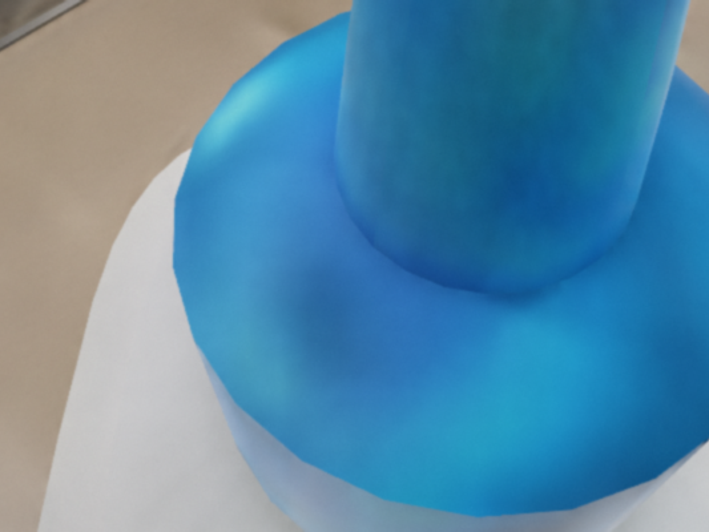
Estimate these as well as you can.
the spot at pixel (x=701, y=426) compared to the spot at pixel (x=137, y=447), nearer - The spot at pixel (x=701, y=426)
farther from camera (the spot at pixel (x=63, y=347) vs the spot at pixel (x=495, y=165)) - The spot at pixel (x=63, y=347)
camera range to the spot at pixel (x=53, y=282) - 23.7 centimetres
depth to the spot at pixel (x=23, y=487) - 21.1 centimetres
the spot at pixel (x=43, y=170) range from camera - 25.5 centimetres
